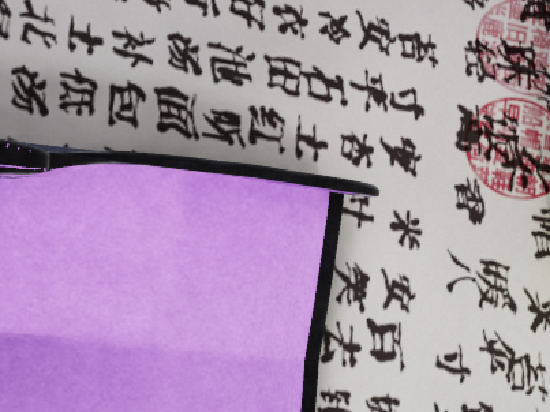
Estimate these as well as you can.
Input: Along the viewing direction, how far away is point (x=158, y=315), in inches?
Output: About 12.4in.
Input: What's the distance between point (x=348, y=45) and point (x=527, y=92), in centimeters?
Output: Around 9.1cm.
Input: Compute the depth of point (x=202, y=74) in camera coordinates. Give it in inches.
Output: 13.5in, roughly.
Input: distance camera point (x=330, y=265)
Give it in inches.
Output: 13.2in or so.
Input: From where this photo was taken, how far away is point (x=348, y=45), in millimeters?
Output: It's about 364mm away.
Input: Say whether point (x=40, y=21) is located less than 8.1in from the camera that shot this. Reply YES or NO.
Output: NO
